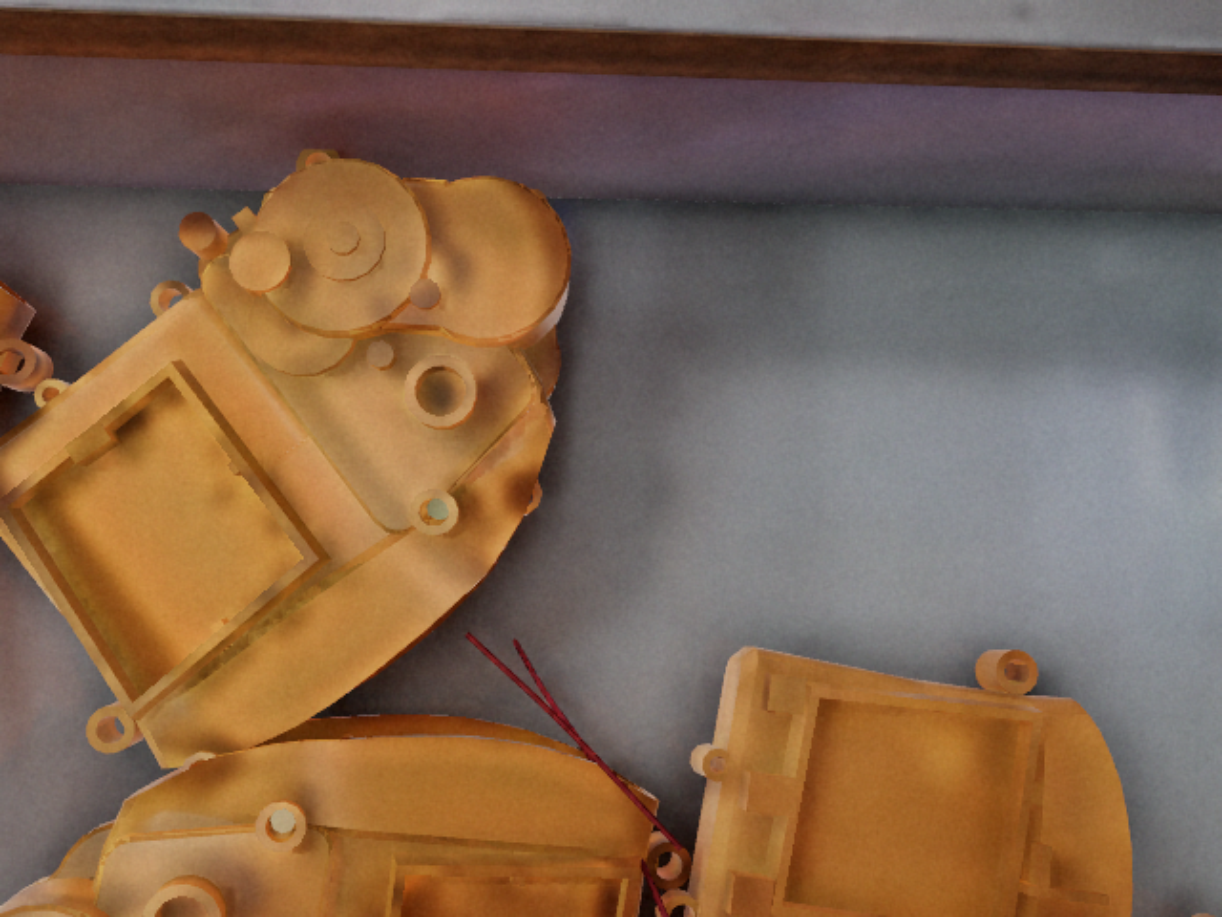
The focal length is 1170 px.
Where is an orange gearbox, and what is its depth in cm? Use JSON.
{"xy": [189, 453], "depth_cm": 18.8}
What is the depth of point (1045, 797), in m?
0.195
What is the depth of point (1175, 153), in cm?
20.3
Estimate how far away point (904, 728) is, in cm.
19.7
